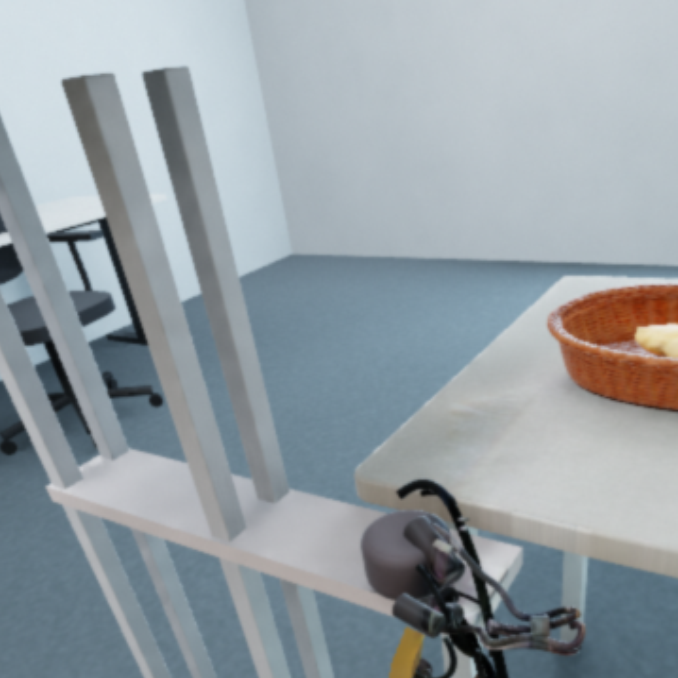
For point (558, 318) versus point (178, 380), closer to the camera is point (178, 380).
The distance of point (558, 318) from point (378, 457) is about 0.275 m.
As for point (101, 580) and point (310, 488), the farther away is point (310, 488).
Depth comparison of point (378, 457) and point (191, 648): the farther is point (191, 648).
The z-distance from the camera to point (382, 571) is 0.457 m.
